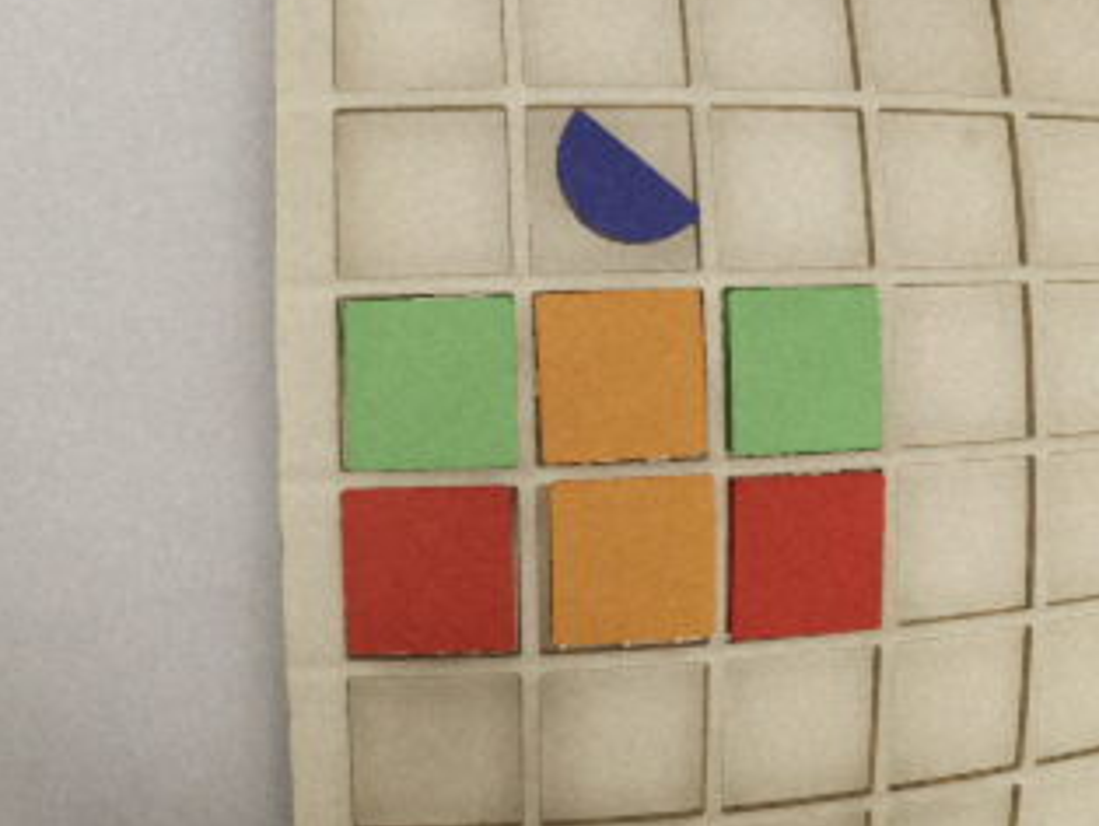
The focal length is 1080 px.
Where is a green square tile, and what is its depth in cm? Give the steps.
Position in the image: (456, 365)
Endpoints: (428, 297), (433, 468)
Size in pixels = sqrt((433 - 428)^2 + (468 - 297)^2) = 171 px
Physical size: about 2.6 cm
Depth = focal length * physical size / size in pixels = 1080 * 2.6 / 171 = 16.4 cm
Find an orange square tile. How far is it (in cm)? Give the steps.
Position in the image: (621, 358)
Endpoints: (536, 380), (703, 370)
Size in pixels = sqrt((703 - 536)^2 + (380 - 370)^2) = 167 px
Physical size: about 2.6 cm
Depth = focal length * physical size / size in pixels = 1080 * 2.6 / 167 = 16.8 cm
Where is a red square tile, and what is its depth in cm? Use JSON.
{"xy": [817, 519], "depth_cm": 16.0}
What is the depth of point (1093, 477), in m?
0.165
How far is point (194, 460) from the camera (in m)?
0.169
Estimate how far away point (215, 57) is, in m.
0.174
